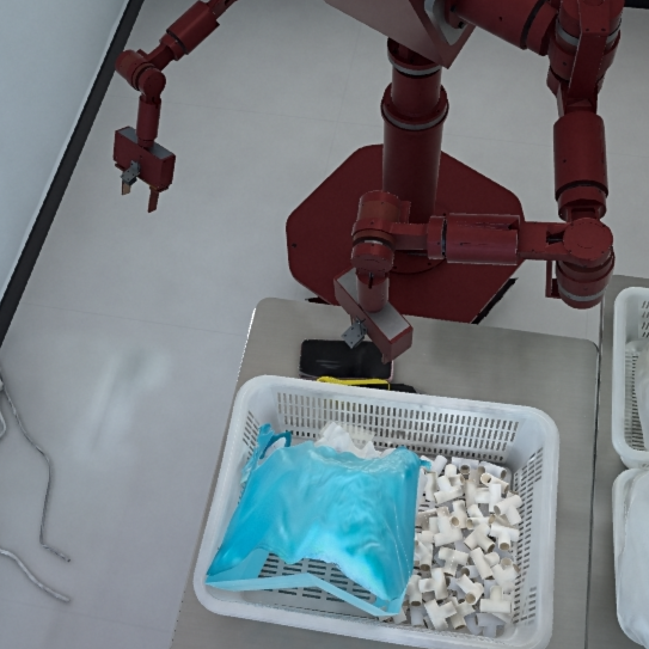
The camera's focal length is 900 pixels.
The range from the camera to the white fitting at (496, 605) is 1.27 m.
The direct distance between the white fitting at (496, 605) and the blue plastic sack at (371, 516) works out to 0.24 m.
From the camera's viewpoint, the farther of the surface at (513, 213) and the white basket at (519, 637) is the surface at (513, 213).
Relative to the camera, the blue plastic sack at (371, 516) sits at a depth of 1.21 m.
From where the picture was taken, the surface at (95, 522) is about 2.22 m away.
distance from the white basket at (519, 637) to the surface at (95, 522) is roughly 1.29 m
